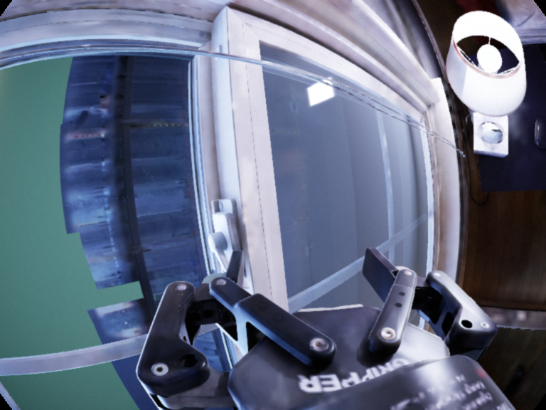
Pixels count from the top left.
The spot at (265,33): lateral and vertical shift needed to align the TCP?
left by 26 millimetres, then up by 191 millimetres

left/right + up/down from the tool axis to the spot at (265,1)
left by 27 millimetres, then up by 221 millimetres

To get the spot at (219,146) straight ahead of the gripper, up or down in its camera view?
up

